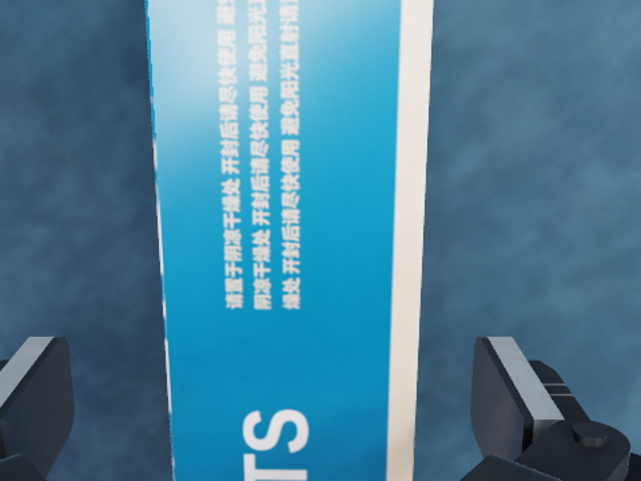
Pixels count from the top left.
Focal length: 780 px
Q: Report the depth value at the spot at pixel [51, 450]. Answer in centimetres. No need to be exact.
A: About 15 centimetres.
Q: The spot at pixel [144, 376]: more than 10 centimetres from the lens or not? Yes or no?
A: yes
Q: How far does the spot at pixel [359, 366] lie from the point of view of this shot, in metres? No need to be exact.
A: About 0.15 metres.
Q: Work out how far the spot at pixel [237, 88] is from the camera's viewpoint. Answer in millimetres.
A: About 137 millimetres from the camera.
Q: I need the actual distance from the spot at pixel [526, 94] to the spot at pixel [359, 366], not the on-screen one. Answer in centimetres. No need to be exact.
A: Roughly 11 centimetres.
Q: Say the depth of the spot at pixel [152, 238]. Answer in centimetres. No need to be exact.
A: About 24 centimetres from the camera.
